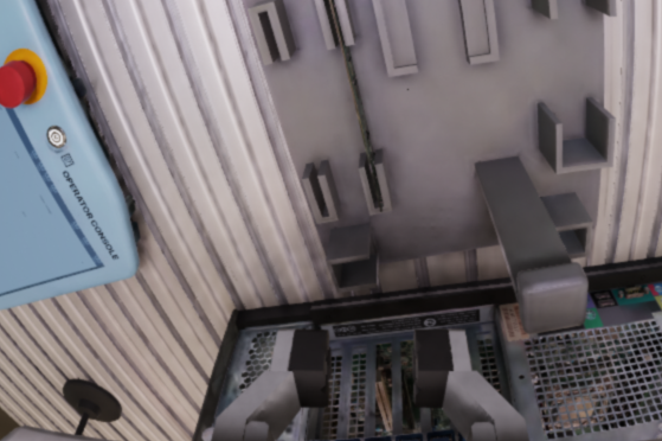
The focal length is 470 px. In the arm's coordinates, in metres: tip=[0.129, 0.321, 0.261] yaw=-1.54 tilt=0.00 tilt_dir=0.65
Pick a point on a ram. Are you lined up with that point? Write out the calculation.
Ram: at (351, 74)
Spot straight below the gripper: (375, 115)
Offset right in the image ≈ -0.014 m
Offset up in the image ≈ 0.034 m
Image right, in the arm's axes = (cos(yaw), sin(yaw)) = (cos(-1.54), sin(-1.54)) = (0.031, -1.000)
Image up, in the arm's axes = (-sin(yaw), cos(yaw)) = (1.000, 0.031)
Move = offset right * image right + offset up * image up = -0.014 * (0.031, -1.000) + 0.034 * (1.000, 0.031) = (0.034, 0.015) m
Goal = tip + move = (0.129, 0.321) + (0.034, 0.015) = (0.163, 0.336) m
Distance to move = sqrt(0.034^2 + 0.015^2) = 0.037 m
Lined up (within 0.02 m)? 0.037 >= 0.02, so no
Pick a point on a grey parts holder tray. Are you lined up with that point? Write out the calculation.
Grey parts holder tray: at (451, 108)
Spot straight below the gripper: (375, 115)
Offset right in the image ≈ 0.046 m
Offset up in the image ≈ 0.006 m
Image right, in the arm's axes = (cos(yaw), sin(yaw)) = (cos(-1.54), sin(-1.54)) = (0.031, -1.000)
Image up, in the arm's axes = (-sin(yaw), cos(yaw)) = (1.000, 0.031)
Move = offset right * image right + offset up * image up = 0.046 * (0.031, -1.000) + 0.006 * (1.000, 0.031) = (0.007, -0.046) m
Goal = tip + move = (0.129, 0.321) + (0.007, -0.046) = (0.136, 0.275) m
Distance to move = sqrt(0.007^2 + (-0.046)^2) = 0.047 m
Lined up (within 0.02 m)? 0.047 >= 0.02, so no
